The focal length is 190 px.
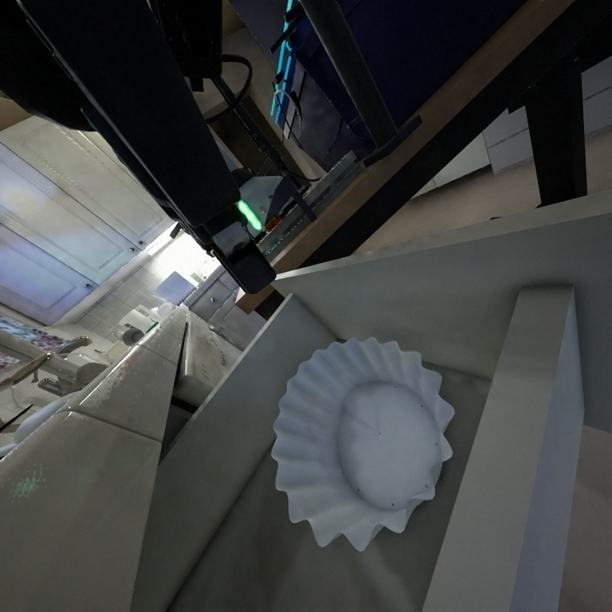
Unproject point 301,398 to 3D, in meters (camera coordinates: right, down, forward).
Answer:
(-0.004, 0.089, 0.184)

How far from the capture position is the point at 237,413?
21.3 cm

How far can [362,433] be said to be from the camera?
6.71 inches

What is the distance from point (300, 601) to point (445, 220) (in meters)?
1.985

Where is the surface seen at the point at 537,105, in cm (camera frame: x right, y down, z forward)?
(76.5, -66.2, 63.6)

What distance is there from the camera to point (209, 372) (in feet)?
0.983

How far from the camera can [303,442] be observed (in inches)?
6.31

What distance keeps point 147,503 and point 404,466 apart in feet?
0.504

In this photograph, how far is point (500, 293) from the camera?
84 millimetres

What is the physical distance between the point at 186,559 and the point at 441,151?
2.110 feet

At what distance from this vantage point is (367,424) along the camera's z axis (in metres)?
0.173

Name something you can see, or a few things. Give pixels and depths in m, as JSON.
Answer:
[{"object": "counter drawer", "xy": [212, 295], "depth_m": 1.532}, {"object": "cabinet door", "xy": [98, 253], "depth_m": 1.410}, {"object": "white fluted container", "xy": [387, 469], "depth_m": 0.144}]

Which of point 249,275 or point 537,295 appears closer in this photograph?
point 537,295

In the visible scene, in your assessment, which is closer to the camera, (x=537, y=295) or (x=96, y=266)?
(x=537, y=295)

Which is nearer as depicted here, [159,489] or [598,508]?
[159,489]

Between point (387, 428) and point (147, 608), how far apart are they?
28.0cm

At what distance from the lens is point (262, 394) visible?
0.227 meters

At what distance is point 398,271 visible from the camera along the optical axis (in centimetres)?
10.9
